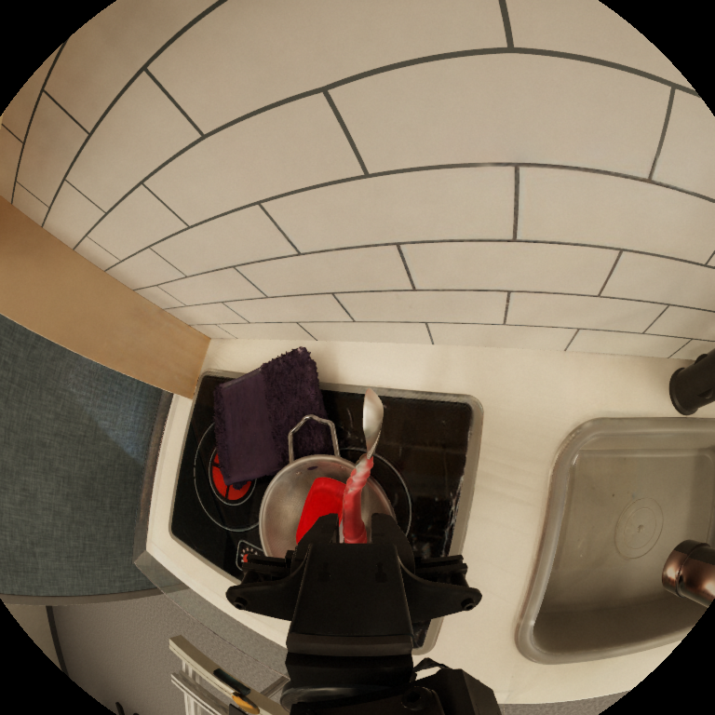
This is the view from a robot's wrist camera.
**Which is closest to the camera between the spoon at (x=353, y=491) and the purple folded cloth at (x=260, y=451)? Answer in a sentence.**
From the camera's viewpoint, the closer of the spoon at (x=353, y=491) and the purple folded cloth at (x=260, y=451) is the spoon.

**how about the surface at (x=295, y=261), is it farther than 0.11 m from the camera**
yes

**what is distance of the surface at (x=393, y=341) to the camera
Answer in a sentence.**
The distance from the camera to the surface at (x=393, y=341) is 0.225 m.

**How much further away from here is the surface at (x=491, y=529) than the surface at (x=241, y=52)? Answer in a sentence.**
The range offset of the surface at (x=491, y=529) beyond the surface at (x=241, y=52) is 0.109 m.

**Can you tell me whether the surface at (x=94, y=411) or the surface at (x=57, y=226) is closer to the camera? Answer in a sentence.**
From the camera's viewpoint, the closer of the surface at (x=94, y=411) and the surface at (x=57, y=226) is the surface at (x=57, y=226).

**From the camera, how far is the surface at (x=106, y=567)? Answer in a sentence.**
Along the camera's viewing axis, the surface at (x=106, y=567) is 0.234 m out.

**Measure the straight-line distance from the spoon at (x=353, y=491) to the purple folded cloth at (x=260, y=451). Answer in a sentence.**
The straight-line distance between the spoon at (x=353, y=491) and the purple folded cloth at (x=260, y=451) is 0.090 m.

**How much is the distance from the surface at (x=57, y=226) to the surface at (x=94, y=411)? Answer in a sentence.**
As the crow flies, the surface at (x=57, y=226) to the surface at (x=94, y=411) is 0.243 m.

